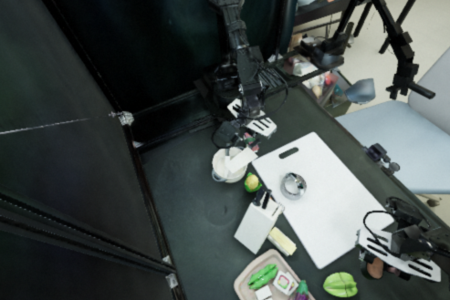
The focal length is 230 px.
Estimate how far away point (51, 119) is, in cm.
34.9
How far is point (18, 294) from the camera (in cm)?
17.4
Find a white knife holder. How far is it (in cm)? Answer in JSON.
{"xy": [256, 222], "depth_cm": 59.7}
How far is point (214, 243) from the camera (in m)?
0.667
